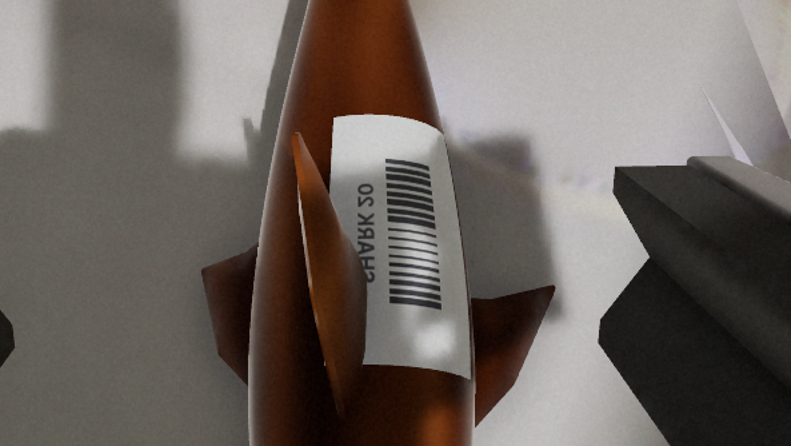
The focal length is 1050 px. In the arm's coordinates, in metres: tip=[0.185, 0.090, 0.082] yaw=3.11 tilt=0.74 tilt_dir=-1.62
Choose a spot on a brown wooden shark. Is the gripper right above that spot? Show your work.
Brown wooden shark: pixel (394, 306)
Going straight down, the gripper lands at: (302, 370)
Offset right in the image ≈ 0.014 m
Offset up in the image ≈ 0.009 m
Image right, in the arm's axes = (cos(yaw), sin(yaw)) = (cos(3.11), sin(3.11)) = (-1.000, 0.032)
Image up, in the arm's axes = (-sin(yaw), cos(yaw)) = (-0.032, -1.000)
Move = offset right × image right + offset up × image up = 0.014 × (-1.000, 0.032) + 0.009 × (-0.032, -1.000) = (-0.014, -0.009) m
New position = tip + move = (0.185, 0.090) + (-0.014, -0.009) = (0.171, 0.081) m
Distance to move = √((-0.014)² + (-0.009)²) = 0.017 m
Lined up (within 0.02 m)? 0.017 < 0.02, so yes
